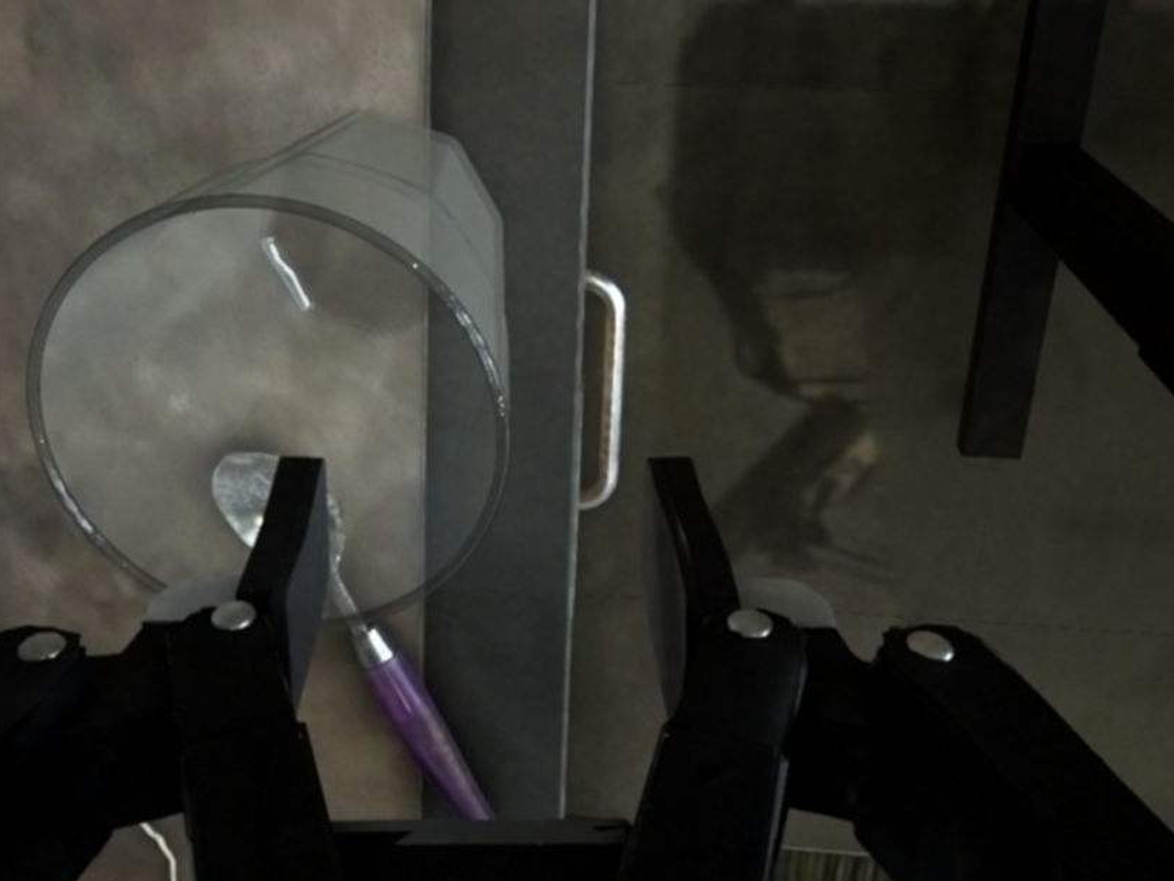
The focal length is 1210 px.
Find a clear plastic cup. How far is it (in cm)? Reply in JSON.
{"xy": [381, 298], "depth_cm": 34.0}
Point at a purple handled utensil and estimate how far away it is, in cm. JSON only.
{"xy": [450, 784], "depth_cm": 39.3}
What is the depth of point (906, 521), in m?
1.327
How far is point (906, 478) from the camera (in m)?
1.307
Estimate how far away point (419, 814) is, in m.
0.417
